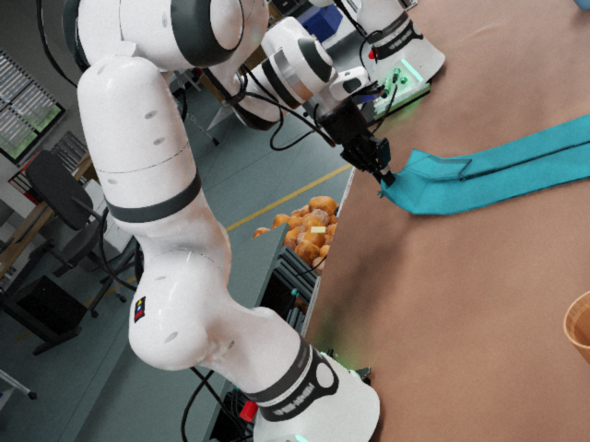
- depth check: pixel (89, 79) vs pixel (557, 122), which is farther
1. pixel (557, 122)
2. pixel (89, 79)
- 1
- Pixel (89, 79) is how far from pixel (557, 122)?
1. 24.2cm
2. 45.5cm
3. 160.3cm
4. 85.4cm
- 4
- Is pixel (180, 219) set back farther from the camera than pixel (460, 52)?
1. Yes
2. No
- 2
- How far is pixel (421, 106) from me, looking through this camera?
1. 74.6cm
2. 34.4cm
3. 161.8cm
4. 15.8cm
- 3
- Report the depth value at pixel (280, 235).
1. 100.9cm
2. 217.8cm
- 2
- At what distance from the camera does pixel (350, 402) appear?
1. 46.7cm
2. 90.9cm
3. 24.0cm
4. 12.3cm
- 2
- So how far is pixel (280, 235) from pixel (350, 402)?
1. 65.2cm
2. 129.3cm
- 2
